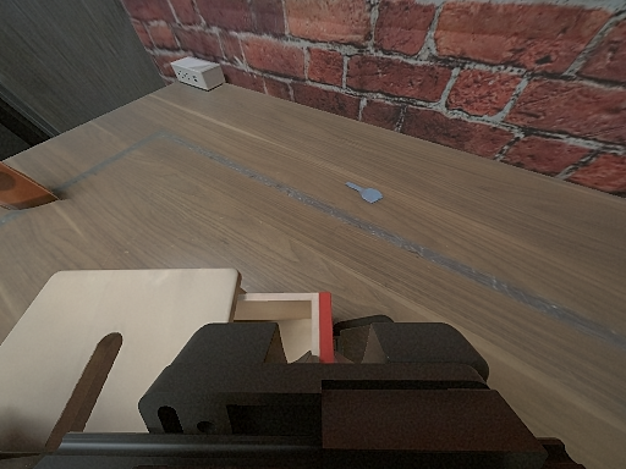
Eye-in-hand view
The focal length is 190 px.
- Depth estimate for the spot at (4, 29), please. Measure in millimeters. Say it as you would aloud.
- nine hundred three millimetres
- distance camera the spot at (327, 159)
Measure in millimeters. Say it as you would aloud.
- three hundred eighty-three millimetres
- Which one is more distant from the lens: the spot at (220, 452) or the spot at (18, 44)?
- the spot at (18, 44)
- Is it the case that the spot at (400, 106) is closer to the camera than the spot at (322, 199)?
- nope
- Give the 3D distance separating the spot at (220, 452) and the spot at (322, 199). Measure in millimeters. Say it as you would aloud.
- three hundred fourteen millimetres
